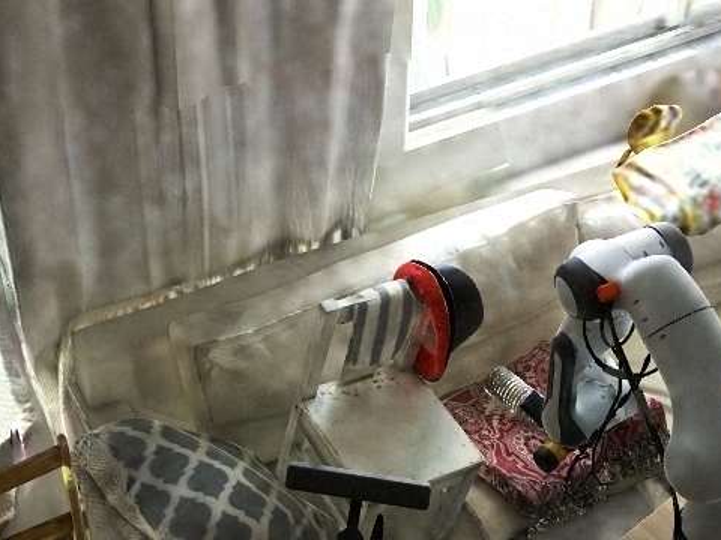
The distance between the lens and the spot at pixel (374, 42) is 2.36 m.
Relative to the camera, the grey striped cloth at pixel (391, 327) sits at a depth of 2.25 m.
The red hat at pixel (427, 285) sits 2.24 m from the camera.
